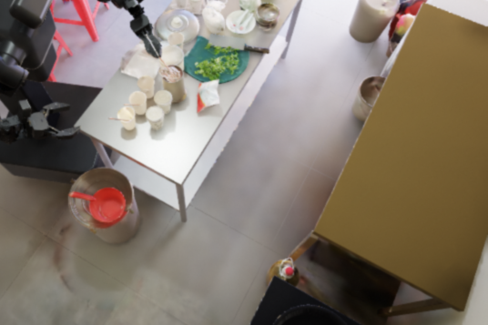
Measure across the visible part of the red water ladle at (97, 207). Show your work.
Physical size ≈ 14.5 cm
Edge pixels: (96, 192), (99, 221)
Size in the image = √((99 - 96)² + (221 - 192)²) = 29 px
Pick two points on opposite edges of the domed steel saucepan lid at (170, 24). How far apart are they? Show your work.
Physical size ≈ 23.1 cm
Edge pixels: (155, 22), (199, 29)
Size in the image = √((199 - 155)² + (29 - 22)²) = 45 px
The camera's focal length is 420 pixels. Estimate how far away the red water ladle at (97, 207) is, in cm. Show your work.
Distance = focal length · physical size / size in the image = 420 · 14.5 / 29 = 210.0 cm
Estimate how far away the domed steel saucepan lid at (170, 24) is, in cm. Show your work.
Distance = focal length · physical size / size in the image = 420 · 23.1 / 45 = 215.6 cm
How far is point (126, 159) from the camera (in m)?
2.527
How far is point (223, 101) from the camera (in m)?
1.998
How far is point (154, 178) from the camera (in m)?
2.476
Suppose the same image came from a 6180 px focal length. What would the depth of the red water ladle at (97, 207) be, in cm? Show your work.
Distance = focal length · physical size / size in the image = 6180 · 14.5 / 29 = 3090.0 cm
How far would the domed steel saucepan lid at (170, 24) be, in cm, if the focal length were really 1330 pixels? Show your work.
Distance = focal length · physical size / size in the image = 1330 · 23.1 / 45 = 682.7 cm
